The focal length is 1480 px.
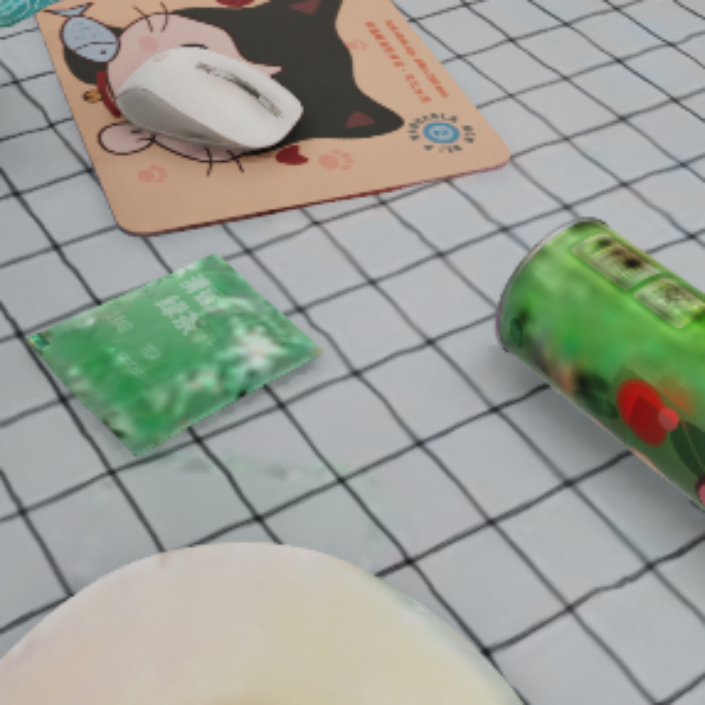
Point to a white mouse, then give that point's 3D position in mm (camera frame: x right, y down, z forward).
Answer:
(245, 102), at (-55, -127, 745)

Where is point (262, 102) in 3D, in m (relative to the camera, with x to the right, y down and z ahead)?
(-0.046, -0.128, 0.751)

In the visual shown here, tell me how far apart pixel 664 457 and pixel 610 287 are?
70 mm

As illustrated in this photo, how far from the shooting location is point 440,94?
2.626 ft

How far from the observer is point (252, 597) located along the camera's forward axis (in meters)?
0.530

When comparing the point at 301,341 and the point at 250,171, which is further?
the point at 250,171

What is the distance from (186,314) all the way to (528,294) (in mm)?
155

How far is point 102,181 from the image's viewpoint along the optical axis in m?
0.728

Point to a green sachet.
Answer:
(156, 353)

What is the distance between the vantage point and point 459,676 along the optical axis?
0.516 meters

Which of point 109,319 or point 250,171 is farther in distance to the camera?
point 250,171

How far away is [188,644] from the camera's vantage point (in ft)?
1.710

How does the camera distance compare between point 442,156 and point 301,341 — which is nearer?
point 301,341

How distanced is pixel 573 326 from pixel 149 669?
0.687 ft

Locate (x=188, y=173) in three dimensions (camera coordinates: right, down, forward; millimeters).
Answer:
(-82, -90, 736)

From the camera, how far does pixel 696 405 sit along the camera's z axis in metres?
0.554

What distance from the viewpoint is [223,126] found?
2.422 ft

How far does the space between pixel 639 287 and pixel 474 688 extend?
172mm

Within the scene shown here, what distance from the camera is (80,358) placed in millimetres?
633
